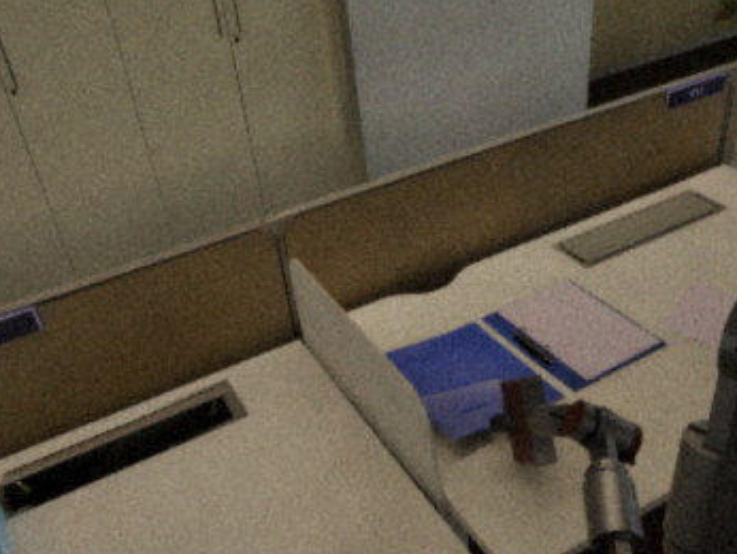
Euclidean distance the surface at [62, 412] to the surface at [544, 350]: 1.0 m.
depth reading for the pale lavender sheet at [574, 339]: 1.6 m.
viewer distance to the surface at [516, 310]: 1.8 m.
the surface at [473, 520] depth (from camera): 1.3 m.
